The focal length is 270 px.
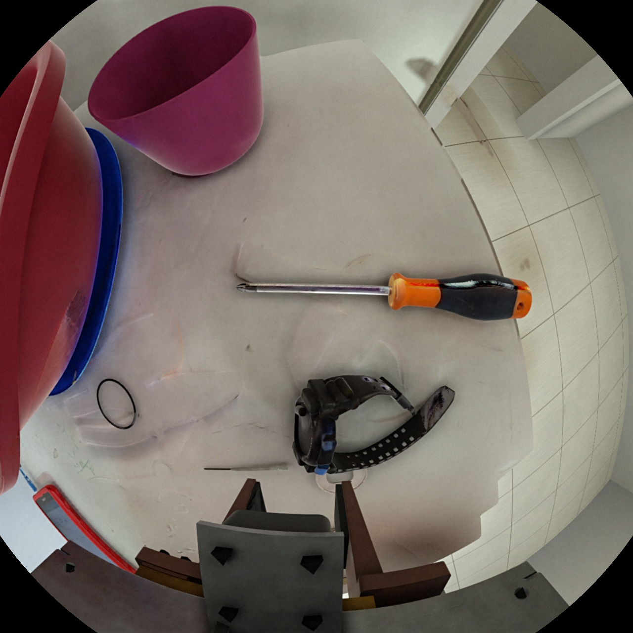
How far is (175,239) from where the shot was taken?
16.8 centimetres

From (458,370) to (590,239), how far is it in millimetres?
1789

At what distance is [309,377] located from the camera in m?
0.177

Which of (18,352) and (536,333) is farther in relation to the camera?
(536,333)

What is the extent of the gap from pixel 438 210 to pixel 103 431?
345 millimetres

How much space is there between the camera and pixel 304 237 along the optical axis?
6.74 inches

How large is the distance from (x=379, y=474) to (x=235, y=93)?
272mm

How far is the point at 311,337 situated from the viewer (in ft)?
0.575

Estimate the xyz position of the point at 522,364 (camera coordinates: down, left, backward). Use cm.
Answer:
(4.2, -18.3, -18.3)

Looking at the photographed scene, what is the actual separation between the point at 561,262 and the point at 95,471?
5.663 ft

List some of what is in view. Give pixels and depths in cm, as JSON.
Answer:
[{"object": "pink plastic cup", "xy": [187, 105], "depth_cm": 8.3}, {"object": "black sport watch", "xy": [343, 390], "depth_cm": 13.9}]

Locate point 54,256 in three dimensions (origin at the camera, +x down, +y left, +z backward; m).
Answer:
(-0.031, 0.138, -0.088)

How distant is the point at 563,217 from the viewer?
916 mm

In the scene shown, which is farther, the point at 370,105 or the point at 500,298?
the point at 370,105

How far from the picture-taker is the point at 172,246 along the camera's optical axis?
6.61 inches

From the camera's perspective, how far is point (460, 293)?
0.151 metres

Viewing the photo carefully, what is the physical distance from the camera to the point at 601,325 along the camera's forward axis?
3.171ft

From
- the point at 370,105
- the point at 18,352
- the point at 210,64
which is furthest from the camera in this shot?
the point at 370,105
